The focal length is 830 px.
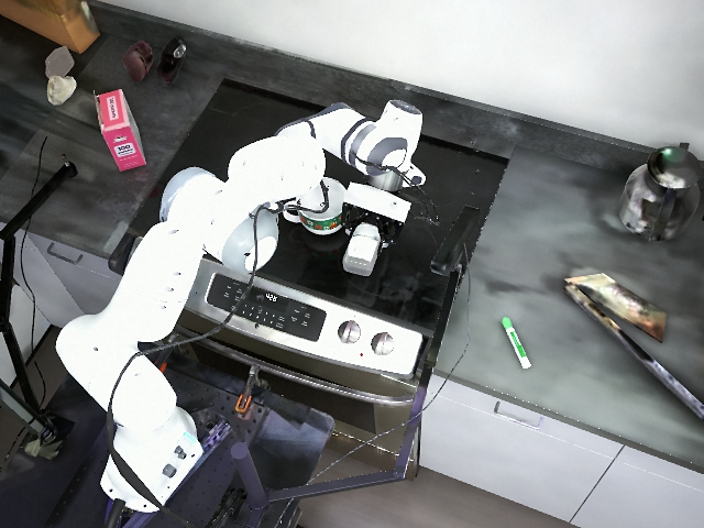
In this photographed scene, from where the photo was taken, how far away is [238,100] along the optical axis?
2.199m

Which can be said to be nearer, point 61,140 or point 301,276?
point 301,276

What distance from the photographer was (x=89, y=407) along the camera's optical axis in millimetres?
1816

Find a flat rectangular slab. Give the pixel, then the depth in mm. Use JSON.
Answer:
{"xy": [597, 283], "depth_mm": 1855}

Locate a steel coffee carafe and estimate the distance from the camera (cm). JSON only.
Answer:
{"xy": [670, 187], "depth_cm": 178.3}

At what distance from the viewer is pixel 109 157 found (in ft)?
6.994

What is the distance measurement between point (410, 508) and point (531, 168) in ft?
3.723

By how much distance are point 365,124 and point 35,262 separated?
1169 mm

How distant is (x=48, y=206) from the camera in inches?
81.25

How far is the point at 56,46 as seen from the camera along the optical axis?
7.697 ft

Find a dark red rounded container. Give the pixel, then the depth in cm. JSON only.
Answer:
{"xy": [134, 59], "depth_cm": 220.1}

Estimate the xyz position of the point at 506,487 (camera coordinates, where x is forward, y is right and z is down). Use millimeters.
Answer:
(2336, 433, 628)

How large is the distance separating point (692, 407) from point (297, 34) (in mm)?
1265

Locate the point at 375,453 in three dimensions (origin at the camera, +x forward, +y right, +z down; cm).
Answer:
(242.7, 6.9, 55.3)

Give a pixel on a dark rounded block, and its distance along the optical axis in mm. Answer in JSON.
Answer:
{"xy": [166, 63], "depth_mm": 2212}

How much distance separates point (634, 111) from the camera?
186.9cm

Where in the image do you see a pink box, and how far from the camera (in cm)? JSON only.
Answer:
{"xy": [119, 125], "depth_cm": 198.7}

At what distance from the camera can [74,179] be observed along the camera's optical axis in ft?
6.895

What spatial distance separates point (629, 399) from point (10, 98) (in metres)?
1.751

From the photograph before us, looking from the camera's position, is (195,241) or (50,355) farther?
(50,355)

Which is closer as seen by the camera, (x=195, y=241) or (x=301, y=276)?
(x=195, y=241)

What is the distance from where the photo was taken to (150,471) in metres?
1.614
